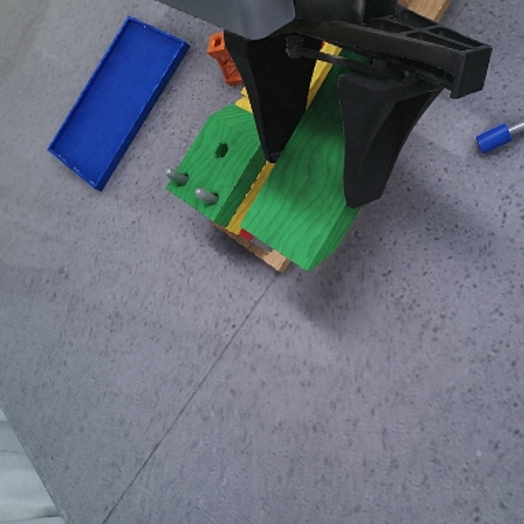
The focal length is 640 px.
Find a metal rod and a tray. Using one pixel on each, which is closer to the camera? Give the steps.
Metal rod: pixel (494, 139), depth ~ 39.6 cm
Tray: pixel (136, 78), depth ~ 61.4 cm
Depths: 39.6 < 61.4
Closer to the camera: metal rod
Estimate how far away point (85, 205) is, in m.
0.607
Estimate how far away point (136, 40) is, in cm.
63.2
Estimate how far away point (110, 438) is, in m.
0.506
